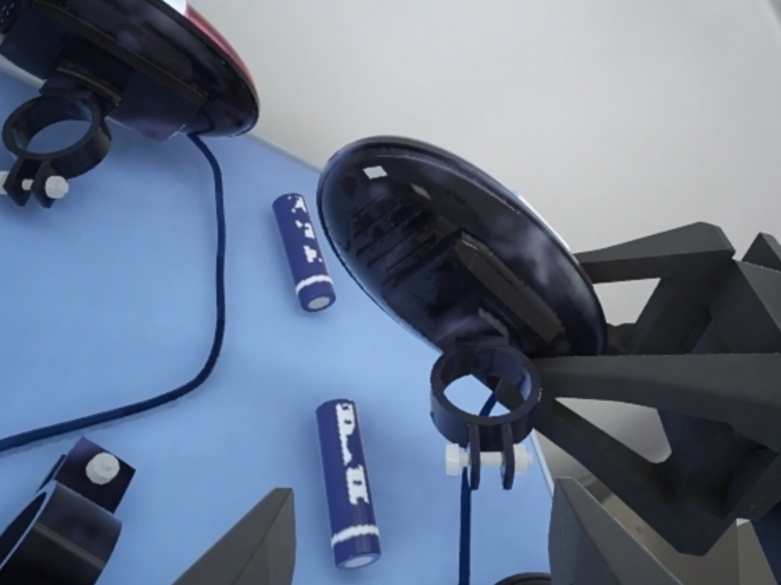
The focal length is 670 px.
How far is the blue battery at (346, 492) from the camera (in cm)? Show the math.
Physical size ≈ 5.1 cm
Edges: (331, 399), (359, 568)
Size in pixels = √((359 - 331)² + (568 - 399)²) = 171 px
Depth = focal length × physical size / size in pixels = 670 × 5.1 / 171 = 20.0 cm
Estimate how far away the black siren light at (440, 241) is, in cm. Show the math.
Physical size ≈ 8.2 cm
Edges: (344, 145), (556, 357)
Size in pixels = √((556 - 344)² + (357 - 145)²) = 300 px
Depth = focal length × physical size / size in pixels = 670 × 8.2 / 300 = 18.3 cm
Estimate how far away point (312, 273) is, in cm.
25.2
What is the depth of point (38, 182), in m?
0.181
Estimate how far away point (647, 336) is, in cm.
24.0
